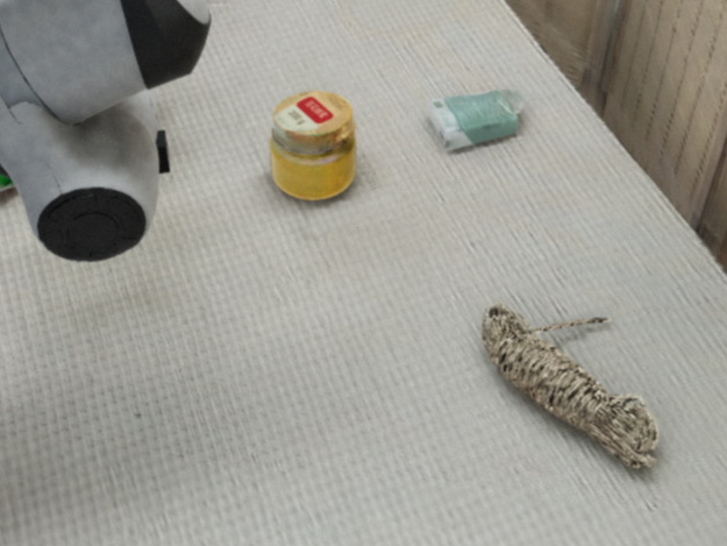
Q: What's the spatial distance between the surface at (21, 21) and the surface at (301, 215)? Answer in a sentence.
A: Measured point to point, the surface at (21, 21) and the surface at (301, 215) are 419 mm apart.
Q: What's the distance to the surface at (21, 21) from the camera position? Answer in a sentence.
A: Along the camera's viewing axis, the surface at (21, 21) is 743 mm out.
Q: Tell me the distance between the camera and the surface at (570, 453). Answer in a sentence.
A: The estimated depth of the surface at (570, 453) from the camera is 941 mm.
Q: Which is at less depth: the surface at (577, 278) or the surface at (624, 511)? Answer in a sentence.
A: From the camera's viewpoint, the closer of the surface at (577, 278) and the surface at (624, 511) is the surface at (624, 511).
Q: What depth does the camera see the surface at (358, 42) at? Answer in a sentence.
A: The estimated depth of the surface at (358, 42) from the camera is 1295 mm.
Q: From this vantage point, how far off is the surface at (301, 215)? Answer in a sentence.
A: Judging by eye, the surface at (301, 215) is 1120 mm from the camera.
